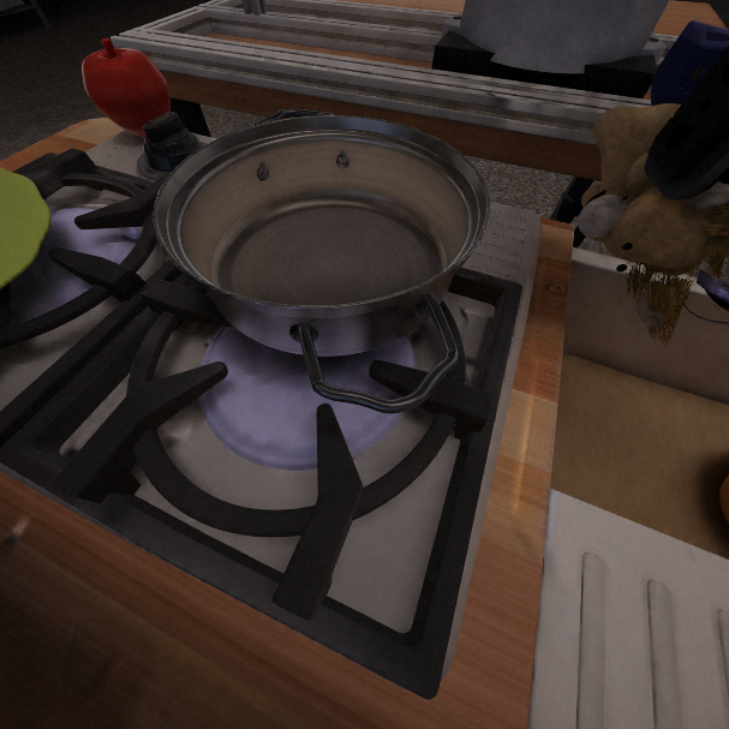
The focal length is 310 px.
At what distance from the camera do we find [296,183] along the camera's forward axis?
13.2 cm

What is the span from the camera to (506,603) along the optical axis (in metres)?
0.091

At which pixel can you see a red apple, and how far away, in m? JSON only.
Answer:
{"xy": [133, 76], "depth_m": 0.179}

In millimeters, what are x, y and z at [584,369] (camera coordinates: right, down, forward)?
(170, 4, 242)

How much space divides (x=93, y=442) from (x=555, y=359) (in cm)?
16.8

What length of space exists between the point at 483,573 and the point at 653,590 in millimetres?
50

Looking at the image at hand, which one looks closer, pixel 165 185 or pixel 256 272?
pixel 165 185

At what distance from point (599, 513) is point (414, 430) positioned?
0.067 m

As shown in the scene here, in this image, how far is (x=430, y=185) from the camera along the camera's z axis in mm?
117

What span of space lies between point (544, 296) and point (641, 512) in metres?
0.153

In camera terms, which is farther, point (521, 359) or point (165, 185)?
point (521, 359)

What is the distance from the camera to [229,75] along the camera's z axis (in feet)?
0.965

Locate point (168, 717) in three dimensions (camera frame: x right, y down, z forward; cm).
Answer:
(-5.0, 9.0, 7.7)

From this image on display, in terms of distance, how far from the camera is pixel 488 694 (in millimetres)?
81

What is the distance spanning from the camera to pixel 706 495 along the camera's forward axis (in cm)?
19.8

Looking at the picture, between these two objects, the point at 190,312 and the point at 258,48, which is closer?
the point at 190,312

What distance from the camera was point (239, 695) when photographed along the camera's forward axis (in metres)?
0.079

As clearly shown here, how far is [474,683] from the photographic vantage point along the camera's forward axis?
8.2 centimetres

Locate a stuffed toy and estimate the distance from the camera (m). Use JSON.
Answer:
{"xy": [627, 144], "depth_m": 0.119}

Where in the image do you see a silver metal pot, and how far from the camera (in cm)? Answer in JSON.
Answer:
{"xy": [352, 257], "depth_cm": 12.1}
